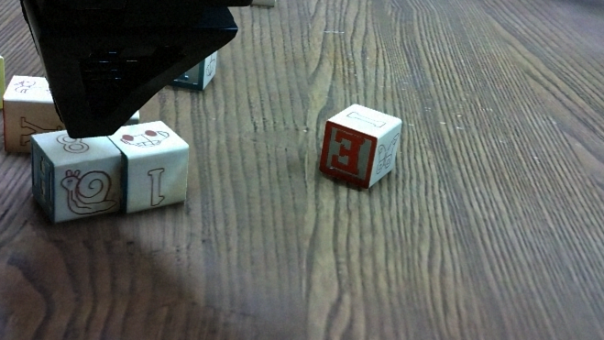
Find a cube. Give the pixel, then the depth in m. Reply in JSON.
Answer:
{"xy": [87, 171], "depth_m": 0.352}

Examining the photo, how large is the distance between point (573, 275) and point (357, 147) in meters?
0.119

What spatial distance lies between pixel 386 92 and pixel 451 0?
0.274m

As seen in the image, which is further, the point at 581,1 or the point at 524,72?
the point at 581,1

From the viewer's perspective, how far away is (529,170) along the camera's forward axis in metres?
0.466

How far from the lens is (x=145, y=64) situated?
0.301 m

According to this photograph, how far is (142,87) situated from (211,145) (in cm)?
14.2

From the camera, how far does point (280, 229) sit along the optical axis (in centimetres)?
37.6

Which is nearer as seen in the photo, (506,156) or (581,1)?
(506,156)

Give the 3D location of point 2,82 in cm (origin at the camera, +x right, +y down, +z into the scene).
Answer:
(-16.1, -4.7, 44.3)

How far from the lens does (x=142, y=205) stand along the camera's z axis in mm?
371

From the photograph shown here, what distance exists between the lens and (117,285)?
324mm

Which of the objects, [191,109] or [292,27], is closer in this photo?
[191,109]

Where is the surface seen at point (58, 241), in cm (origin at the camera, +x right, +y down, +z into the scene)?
(-10.2, 3.0, 34.5)

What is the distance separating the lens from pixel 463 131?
0.504 meters

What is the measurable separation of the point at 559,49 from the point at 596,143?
0.191m

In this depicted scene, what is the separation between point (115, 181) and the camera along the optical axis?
0.362 meters

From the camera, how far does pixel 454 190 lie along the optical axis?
1.419ft
